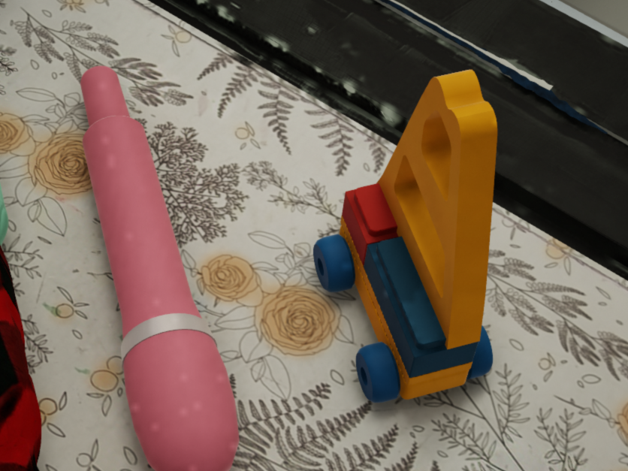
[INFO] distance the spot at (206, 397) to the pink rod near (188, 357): 0.9 in.
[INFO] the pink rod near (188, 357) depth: 28.5 in.
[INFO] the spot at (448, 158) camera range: 27.6 in.
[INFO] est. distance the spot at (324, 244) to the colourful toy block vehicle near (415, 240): 2.5 in.
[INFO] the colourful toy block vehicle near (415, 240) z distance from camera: 29.1 in.
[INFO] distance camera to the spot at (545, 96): 34.5 in.
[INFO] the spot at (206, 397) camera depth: 28.1 in.
